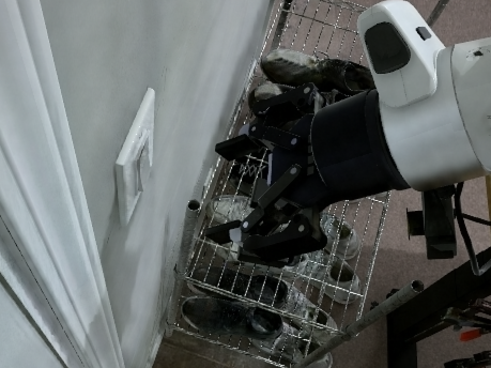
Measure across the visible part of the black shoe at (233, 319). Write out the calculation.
Physical size ≈ 28.7 cm
Edge pixels: (180, 309), (283, 330)
Apparent size = √((283 − 180)² + (330 − 309)²) = 105 px
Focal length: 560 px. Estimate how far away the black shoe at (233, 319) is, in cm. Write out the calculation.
Distance = focal length × physical size / apparent size = 560 × 28.7 / 105 = 153.1 cm
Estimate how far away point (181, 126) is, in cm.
76.9
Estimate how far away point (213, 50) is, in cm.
85.2
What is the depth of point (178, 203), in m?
1.06
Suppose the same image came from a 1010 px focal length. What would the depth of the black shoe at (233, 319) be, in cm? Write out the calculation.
Distance = focal length × physical size / apparent size = 1010 × 28.7 / 105 = 276.1 cm
